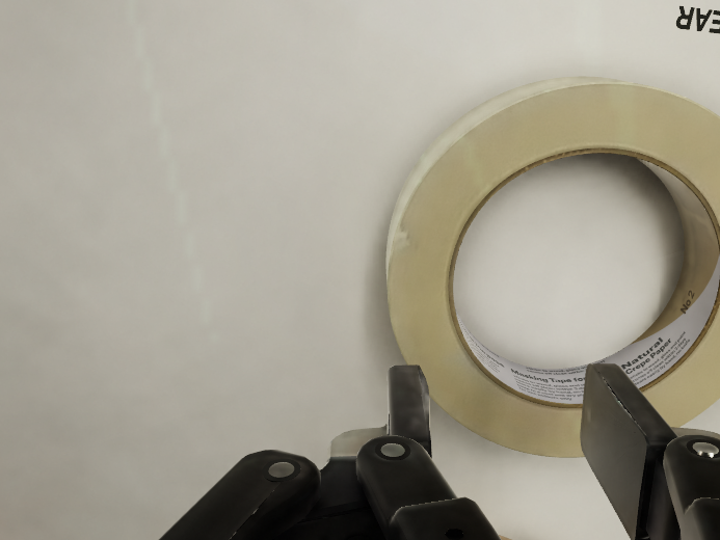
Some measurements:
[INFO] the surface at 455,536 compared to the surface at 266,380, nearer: The surface at 455,536.
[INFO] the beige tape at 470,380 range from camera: 22.8cm.
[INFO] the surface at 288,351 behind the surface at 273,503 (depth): 14.3cm.
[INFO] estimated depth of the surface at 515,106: 20.3cm.
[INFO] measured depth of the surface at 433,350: 22.5cm.
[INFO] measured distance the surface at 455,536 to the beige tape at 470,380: 13.5cm.
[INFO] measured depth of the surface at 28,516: 27.5cm.
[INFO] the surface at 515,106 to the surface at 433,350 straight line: 7.5cm.
